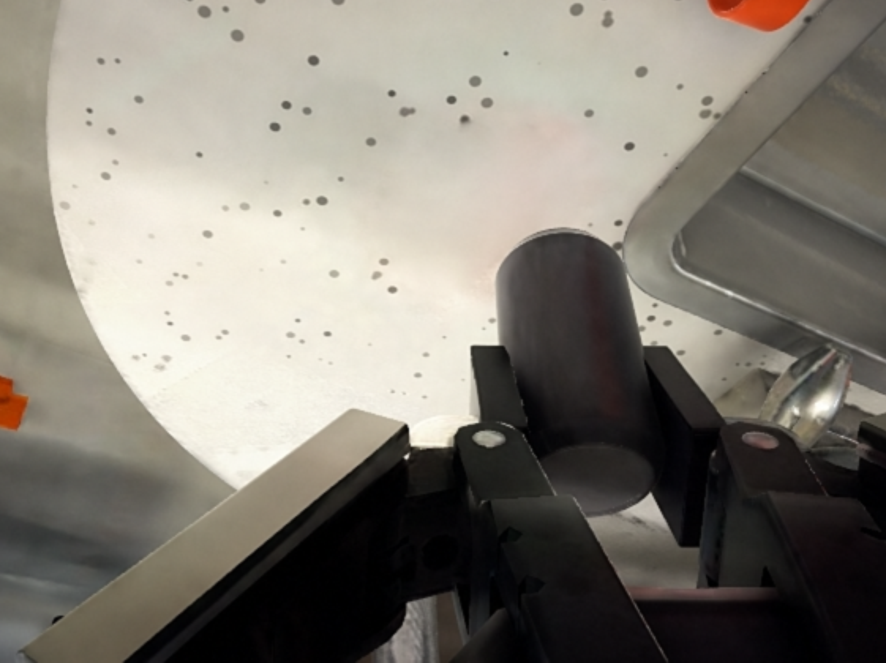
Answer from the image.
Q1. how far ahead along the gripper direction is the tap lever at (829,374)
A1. 8 centimetres.

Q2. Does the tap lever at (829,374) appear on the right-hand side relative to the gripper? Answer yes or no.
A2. Yes.

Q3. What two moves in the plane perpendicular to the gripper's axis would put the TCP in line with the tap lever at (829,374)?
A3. 10 centimetres to the right / 4 centimetres down.

